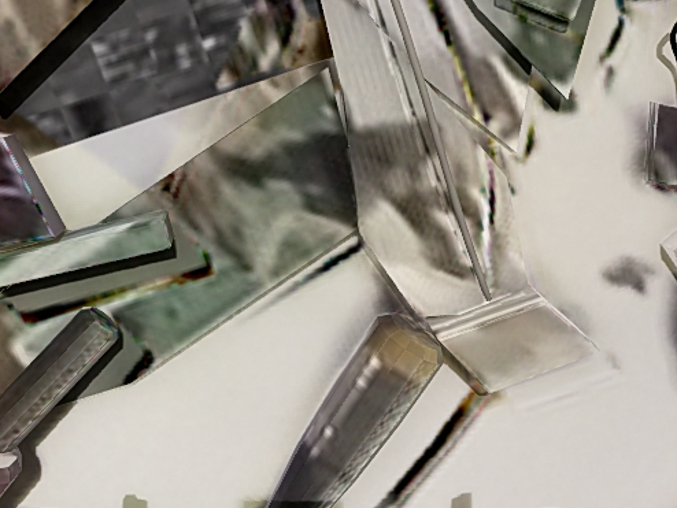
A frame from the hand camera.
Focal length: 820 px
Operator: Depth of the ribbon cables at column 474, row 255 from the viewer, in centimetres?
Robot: The depth is 21.2 centimetres.
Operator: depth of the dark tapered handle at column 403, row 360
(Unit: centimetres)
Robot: That's 20.7 centimetres.
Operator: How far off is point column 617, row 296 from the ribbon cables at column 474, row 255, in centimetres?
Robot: Approximately 4.9 centimetres.
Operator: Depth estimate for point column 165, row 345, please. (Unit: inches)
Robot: The depth is 8.5 inches.
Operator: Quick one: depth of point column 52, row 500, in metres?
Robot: 0.231 metres or so.
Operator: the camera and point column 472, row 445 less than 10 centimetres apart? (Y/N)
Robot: N
